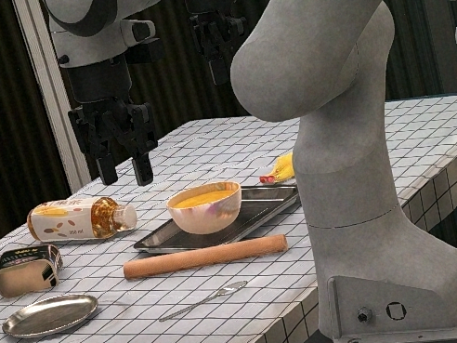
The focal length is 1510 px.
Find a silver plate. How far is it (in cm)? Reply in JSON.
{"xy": [38, 324], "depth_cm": 211.6}
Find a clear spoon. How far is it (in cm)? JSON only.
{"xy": [225, 290], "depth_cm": 204.8}
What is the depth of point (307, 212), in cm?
174.8
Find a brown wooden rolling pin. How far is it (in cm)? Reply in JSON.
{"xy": [183, 258], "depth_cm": 217.4}
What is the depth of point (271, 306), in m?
1.95
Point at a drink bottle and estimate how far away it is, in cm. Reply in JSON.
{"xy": [74, 225], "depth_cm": 243.0}
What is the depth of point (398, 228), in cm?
173.7
